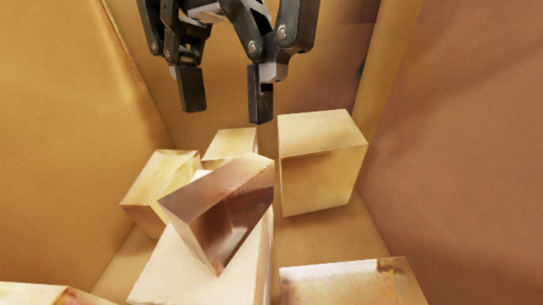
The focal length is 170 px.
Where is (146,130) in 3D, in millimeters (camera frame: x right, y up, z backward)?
(-333, 58, -454)

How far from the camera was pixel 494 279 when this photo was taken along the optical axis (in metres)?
0.17

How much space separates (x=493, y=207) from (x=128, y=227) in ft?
2.02

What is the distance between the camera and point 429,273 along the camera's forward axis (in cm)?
24.7

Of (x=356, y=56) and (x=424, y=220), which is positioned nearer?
(x=424, y=220)

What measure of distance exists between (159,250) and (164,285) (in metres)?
0.05

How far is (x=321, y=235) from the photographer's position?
1.225ft

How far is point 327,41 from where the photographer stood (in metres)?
0.37

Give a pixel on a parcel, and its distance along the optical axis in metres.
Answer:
[208, 202], 0.151 metres

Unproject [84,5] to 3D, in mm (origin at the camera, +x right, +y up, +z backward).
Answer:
(-339, 265, -311)

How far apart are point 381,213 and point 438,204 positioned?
0.468 ft

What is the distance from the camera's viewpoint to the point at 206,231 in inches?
5.93

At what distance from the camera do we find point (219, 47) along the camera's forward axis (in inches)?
15.33

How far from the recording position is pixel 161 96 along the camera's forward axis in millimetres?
468

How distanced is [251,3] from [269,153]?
48.9 cm

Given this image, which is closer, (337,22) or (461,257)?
(461,257)

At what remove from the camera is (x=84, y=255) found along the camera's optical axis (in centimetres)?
30.9

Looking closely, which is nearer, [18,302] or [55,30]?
[18,302]
